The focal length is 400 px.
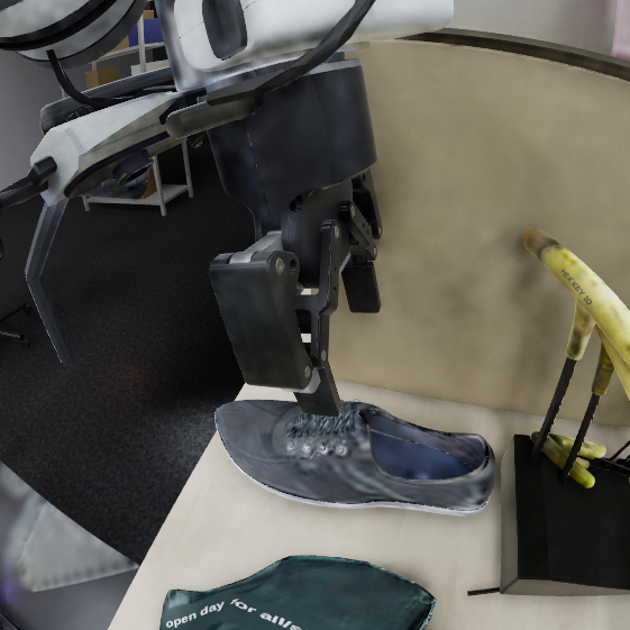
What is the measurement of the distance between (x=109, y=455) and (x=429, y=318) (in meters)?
1.417

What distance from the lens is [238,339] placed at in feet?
0.515

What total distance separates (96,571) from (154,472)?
3.288 ft

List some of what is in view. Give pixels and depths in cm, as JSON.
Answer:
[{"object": "dark gray sneaker", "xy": [275, 453], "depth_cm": 30.4}, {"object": "black key stand", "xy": [555, 560], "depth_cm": 20.3}]

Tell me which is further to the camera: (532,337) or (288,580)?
(532,337)

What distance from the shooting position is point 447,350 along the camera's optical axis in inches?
13.55

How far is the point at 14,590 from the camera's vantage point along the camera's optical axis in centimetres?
31.0

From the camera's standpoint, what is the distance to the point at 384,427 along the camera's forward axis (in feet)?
1.089

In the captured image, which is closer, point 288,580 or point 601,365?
point 601,365

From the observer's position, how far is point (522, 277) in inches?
10.84

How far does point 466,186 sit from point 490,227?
3.5 centimetres

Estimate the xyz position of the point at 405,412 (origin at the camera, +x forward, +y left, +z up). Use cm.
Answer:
(38.0, -8.8, -9.7)

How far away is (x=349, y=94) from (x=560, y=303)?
0.239 m

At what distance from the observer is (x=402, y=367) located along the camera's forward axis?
0.375 metres

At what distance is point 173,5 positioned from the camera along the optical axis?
4.42 inches

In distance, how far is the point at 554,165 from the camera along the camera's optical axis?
0.217 meters

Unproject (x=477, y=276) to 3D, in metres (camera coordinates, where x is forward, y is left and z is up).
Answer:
(0.289, -0.125, 0.029)
